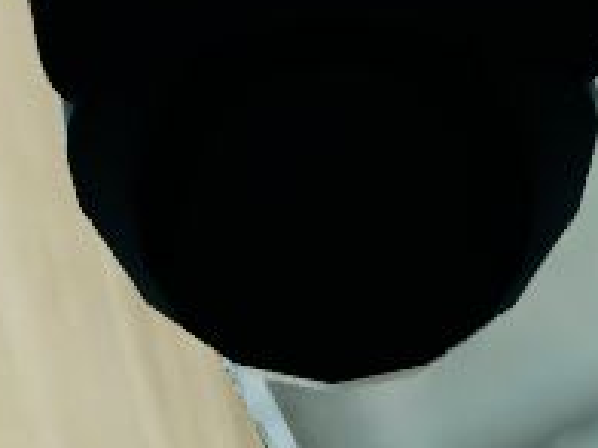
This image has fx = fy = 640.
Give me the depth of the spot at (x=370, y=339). 2.1 centimetres
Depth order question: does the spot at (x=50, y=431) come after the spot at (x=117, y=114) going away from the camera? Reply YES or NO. YES
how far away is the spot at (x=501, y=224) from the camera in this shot 2.2 centimetres
